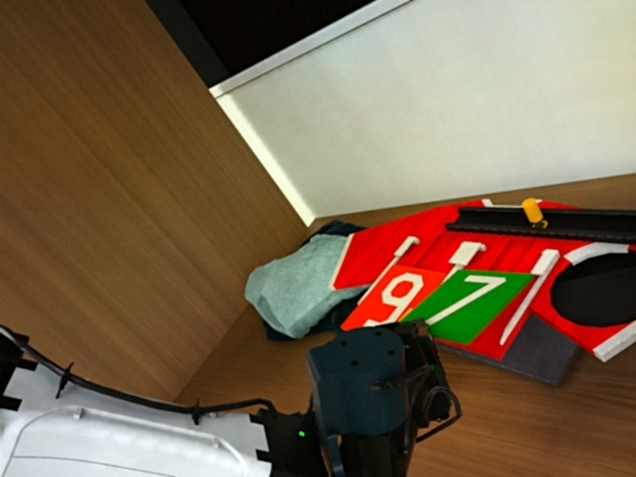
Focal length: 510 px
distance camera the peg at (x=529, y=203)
61.7 cm
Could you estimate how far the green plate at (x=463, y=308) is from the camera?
54.5 cm
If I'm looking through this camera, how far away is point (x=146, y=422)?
33.9 cm
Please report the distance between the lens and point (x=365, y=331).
39.5 cm
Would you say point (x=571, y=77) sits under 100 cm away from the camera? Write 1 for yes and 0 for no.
1
